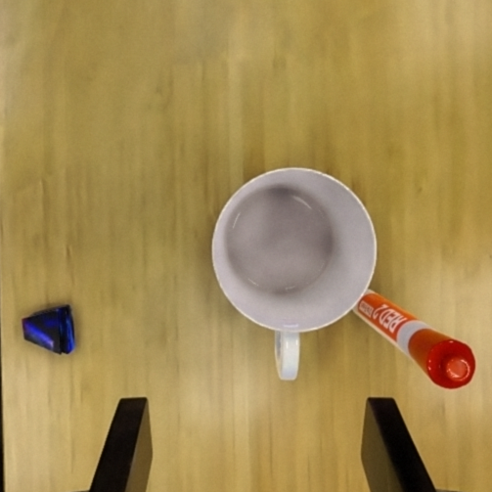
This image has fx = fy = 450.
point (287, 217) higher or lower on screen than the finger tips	higher
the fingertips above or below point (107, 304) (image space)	below
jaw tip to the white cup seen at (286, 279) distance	14.6 cm
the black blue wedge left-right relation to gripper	left
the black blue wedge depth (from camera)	27.0 cm
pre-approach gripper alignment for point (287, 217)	right by 2.3 cm / up by 0.5 cm
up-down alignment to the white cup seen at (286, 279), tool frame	down by 2.9 cm
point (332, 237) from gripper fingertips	15.5 cm
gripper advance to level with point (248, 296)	11.2 cm
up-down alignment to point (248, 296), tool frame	down by 2.5 cm
